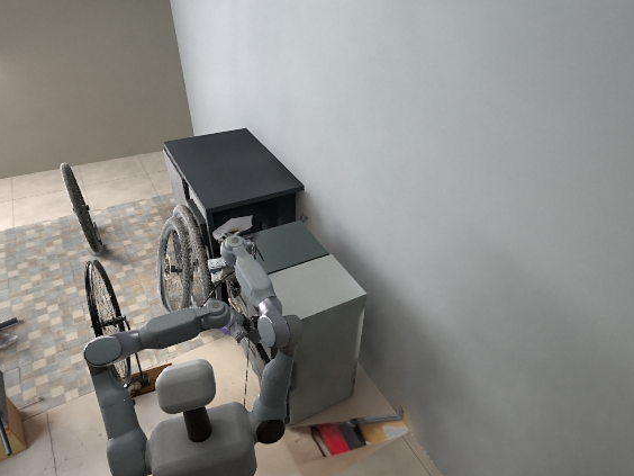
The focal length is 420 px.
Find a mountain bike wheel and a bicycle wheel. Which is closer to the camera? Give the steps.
Mountain bike wheel: pixel (187, 285), depth ≈ 229.1 cm
Bicycle wheel: pixel (99, 325), depth ≈ 173.7 cm
Compare the depths: 173.7 < 229.1
Answer: bicycle wheel
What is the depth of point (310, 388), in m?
2.03
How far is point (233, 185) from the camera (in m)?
2.35
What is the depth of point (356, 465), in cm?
202.5
